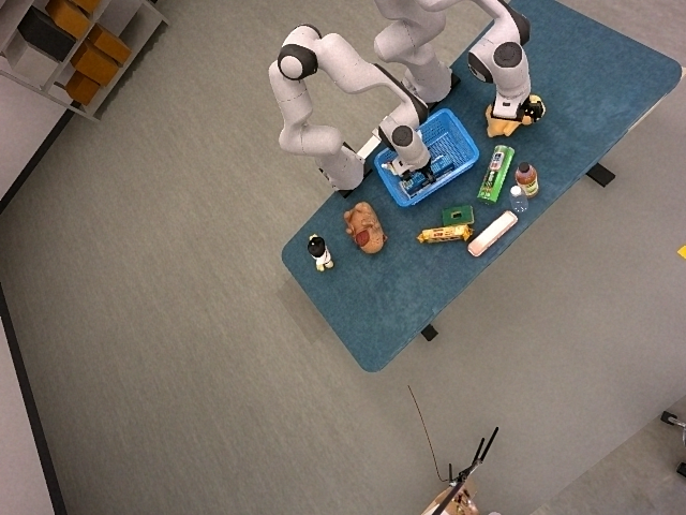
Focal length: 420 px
the yellow biscuit pack at pixel (440, 235) depth value	5.1 ft.
3D dist the blue basket at pixel (389, 180) to the green chips can at pixel (495, 182)	1.3 ft.
estimated 3D distance, the pink case at pixel (476, 244) to the yellow biscuit pack at pixel (440, 235)	0.4 ft.
the spot at pixel (345, 259) z-depth	5.9 ft.
depth reading for the brown plush toy at pixel (368, 241)	5.4 ft.
sensor-to-blue basket at pixel (389, 180) distance	5.5 ft.
